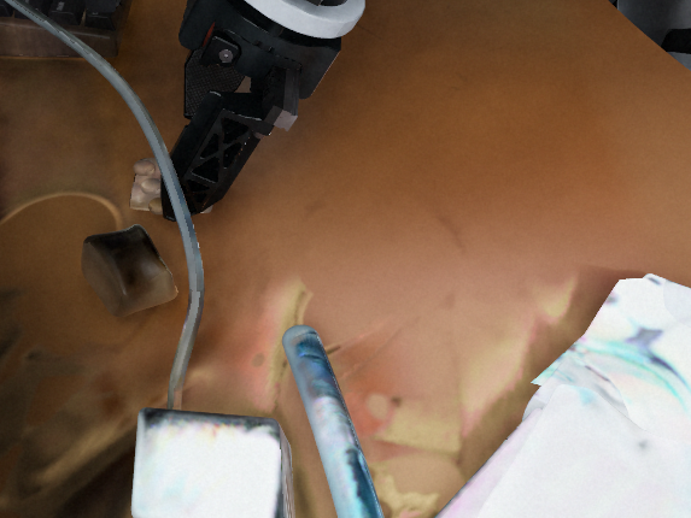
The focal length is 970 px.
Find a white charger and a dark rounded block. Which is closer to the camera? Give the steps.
White charger: at (175, 463), depth ≈ 31.9 cm
Dark rounded block: at (130, 255), depth ≈ 38.4 cm
Compare the depths: 31.9 < 38.4
Closer to the camera: white charger
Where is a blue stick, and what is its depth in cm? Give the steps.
Location: (308, 353)
Endpoints: (320, 457), (360, 444)
Apparent span = √((360 - 320)² + (457 - 444)²) = 42 px
Actual span ≈ 1.5 cm
Distance from the camera = focal length · actual span / apparent span = 970 · 1.5 / 42 = 34.6 cm
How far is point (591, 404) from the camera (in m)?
0.34
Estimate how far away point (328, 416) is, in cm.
35.4
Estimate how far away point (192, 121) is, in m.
0.39
